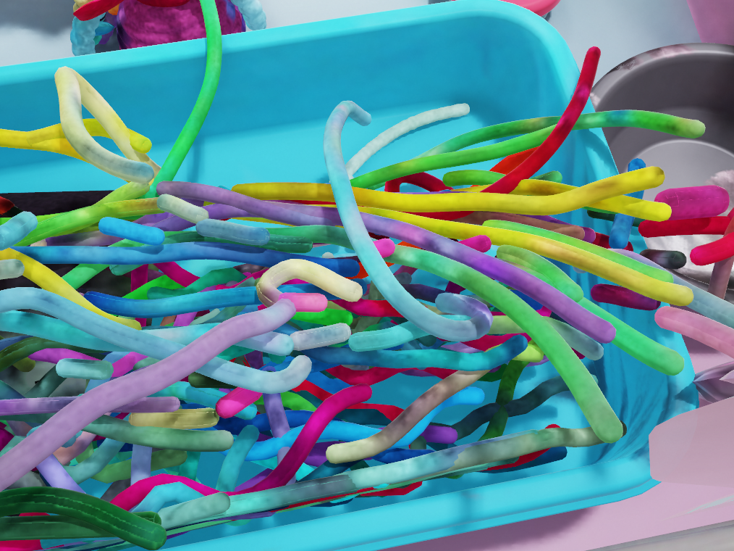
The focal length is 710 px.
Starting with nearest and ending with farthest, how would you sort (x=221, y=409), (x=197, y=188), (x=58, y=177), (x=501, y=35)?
(x=221, y=409), (x=197, y=188), (x=501, y=35), (x=58, y=177)

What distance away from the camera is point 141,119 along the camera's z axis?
0.350m

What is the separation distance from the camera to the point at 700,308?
0.214 m

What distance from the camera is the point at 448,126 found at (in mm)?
380

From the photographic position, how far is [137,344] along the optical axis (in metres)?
0.211

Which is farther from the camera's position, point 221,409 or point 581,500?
point 581,500

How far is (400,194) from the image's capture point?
10.40 inches

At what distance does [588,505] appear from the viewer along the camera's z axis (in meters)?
0.249

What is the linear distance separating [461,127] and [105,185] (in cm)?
18.9

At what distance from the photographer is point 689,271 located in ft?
1.132

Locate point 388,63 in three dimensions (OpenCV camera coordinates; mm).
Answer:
(11, -105, 350)

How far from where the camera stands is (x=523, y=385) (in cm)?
32.4

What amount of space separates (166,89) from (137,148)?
0.208 ft

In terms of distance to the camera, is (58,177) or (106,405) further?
(58,177)

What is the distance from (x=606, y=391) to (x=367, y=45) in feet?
0.641

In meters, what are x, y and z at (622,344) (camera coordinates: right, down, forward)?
(0.074, 0.020, 0.204)

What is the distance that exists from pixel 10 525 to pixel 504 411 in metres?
0.177
